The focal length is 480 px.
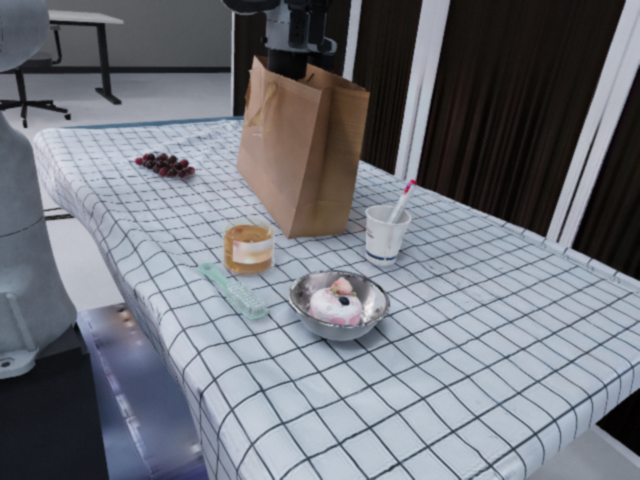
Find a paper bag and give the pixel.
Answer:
(314, 170)

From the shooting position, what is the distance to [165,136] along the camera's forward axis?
1.36m

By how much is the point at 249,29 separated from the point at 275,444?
1.78 meters

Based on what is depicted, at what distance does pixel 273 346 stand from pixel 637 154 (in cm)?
90.7

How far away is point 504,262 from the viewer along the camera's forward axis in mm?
866

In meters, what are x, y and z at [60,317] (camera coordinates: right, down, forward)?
(-0.299, 0.089, 0.551)

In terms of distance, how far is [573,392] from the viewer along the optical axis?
0.58 meters

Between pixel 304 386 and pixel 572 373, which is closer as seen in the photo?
pixel 304 386

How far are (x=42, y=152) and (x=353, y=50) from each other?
108.3 centimetres

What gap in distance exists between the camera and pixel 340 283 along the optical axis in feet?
2.10

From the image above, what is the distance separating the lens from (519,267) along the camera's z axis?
0.85 metres

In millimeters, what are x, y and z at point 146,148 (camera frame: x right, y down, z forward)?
(-456, -240, 1257)

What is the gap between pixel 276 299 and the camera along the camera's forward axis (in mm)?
693

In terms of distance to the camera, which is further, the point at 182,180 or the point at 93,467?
the point at 182,180

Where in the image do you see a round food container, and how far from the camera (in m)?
(239,254), 0.718 m

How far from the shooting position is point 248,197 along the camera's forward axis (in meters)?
1.03

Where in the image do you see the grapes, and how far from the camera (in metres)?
(162, 170), 1.076 metres

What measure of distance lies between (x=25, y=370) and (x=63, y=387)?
0.236 feet

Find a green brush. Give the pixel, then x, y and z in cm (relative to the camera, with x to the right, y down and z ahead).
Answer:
(241, 294), at (-10.9, 7.6, 66.7)

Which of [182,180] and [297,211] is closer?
[297,211]

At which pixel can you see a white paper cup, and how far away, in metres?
(382, 250), 0.794 metres

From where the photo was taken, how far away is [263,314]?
0.65 metres
